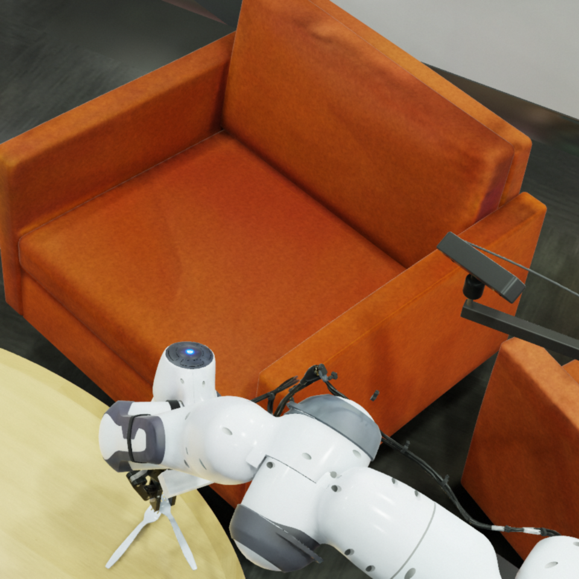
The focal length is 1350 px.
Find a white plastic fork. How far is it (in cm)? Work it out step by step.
Pixel: (184, 545)
Edges: (161, 501), (191, 569)
Size in pixels = √((191 - 161)² + (569 - 501)²) = 74 px
Real size ≈ 12.4 cm
Depth = focal length × real size / size in pixels = 1350 × 12.4 / 74 = 226.2 cm
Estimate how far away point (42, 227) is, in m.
2.838
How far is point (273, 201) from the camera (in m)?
2.974
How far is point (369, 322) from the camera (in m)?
2.515
